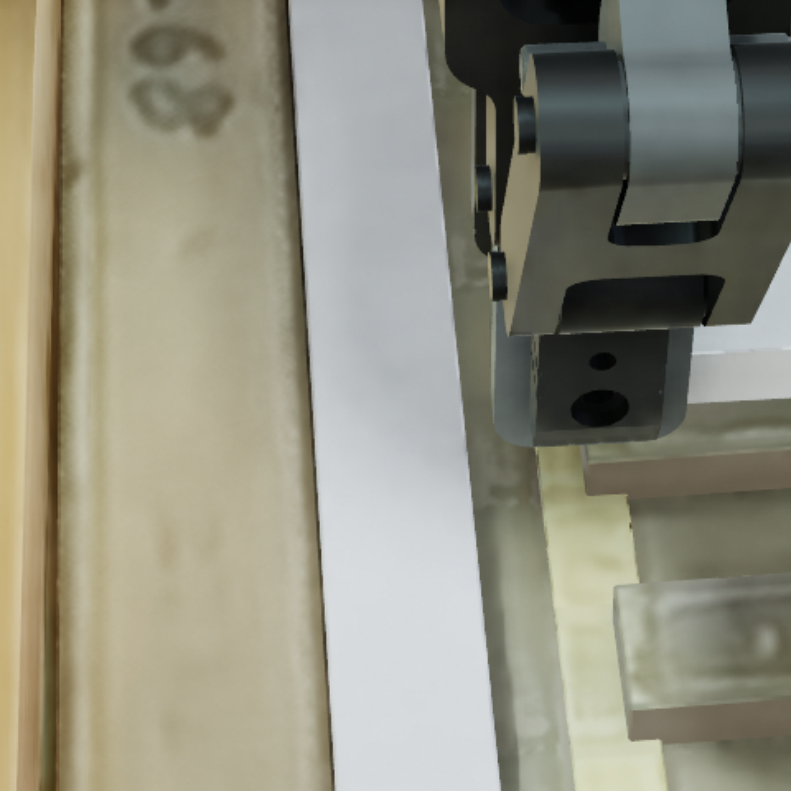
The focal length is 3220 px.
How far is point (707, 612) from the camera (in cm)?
47.5
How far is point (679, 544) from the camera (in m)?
0.496
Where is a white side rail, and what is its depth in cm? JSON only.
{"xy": [366, 88], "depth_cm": 54.0}
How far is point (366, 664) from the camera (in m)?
0.463
